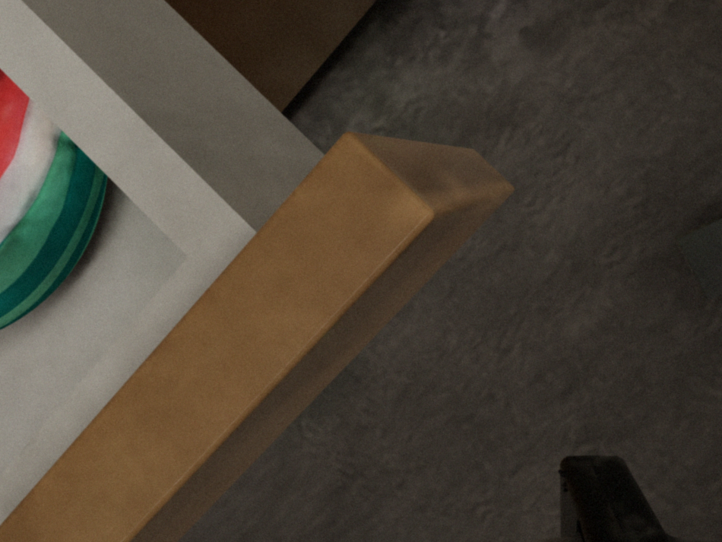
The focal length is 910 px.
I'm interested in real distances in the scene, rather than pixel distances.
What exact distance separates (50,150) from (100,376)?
9.3cm

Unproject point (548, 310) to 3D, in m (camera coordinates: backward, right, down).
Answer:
(-0.962, 0.197, 0.042)

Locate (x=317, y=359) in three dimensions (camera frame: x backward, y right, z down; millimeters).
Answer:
(-168, -8, 16)

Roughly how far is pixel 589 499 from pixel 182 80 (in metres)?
0.134

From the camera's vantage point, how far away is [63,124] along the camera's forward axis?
17.6 centimetres

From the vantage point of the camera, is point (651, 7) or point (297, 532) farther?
point (297, 532)

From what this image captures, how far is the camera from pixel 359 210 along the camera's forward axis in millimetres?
135

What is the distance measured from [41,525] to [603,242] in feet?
2.775

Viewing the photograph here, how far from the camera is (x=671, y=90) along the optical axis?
90.9cm

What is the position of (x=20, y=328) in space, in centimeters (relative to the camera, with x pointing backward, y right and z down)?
(-29.1, -10.9, 1.8)

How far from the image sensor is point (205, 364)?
144mm

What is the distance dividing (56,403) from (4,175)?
8.2 centimetres

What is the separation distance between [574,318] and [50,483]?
33.43 inches

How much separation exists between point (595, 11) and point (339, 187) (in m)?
0.854

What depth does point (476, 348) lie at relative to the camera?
0.984 meters

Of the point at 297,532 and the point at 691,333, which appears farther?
the point at 297,532

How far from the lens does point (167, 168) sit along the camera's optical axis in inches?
6.77

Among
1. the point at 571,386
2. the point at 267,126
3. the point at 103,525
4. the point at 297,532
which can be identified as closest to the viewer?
the point at 103,525

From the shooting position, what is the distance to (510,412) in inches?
38.71

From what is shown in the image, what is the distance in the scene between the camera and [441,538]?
3.339 ft

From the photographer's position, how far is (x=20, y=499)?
0.617 feet

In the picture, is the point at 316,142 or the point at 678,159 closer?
the point at 678,159

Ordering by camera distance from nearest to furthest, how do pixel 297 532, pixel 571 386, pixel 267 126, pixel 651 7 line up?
pixel 267 126 < pixel 651 7 < pixel 571 386 < pixel 297 532
